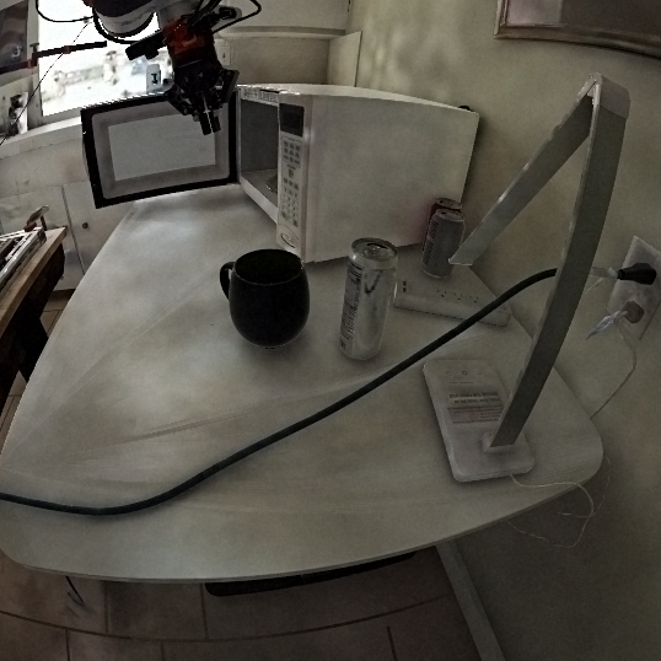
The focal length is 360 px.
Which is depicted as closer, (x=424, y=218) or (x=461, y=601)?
(x=424, y=218)

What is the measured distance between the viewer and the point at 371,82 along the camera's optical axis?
3.706ft

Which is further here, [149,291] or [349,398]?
[149,291]

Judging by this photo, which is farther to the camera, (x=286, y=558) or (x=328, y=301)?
(x=328, y=301)

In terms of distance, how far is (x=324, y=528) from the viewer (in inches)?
12.02

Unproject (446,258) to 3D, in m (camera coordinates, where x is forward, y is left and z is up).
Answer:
(0.630, -0.212, 0.132)

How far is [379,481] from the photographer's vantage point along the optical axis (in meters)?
0.348

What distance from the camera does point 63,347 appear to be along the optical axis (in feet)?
1.481

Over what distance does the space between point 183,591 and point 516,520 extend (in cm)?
88.9

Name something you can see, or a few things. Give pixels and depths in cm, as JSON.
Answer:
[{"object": "white desk lamp", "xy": [488, 410], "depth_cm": 40.5}, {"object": "silver can", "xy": [374, 257], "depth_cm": 39.1}]

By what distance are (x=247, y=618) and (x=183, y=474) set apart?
756mm

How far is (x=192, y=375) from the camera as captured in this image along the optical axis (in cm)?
43.9

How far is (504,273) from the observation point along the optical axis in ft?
2.081

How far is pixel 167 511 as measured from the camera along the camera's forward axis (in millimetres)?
300

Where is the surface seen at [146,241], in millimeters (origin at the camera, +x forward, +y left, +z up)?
(712, 406, 194)

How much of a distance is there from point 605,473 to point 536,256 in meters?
0.379

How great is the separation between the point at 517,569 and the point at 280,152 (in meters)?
0.968

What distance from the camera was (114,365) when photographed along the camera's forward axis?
43.7 cm
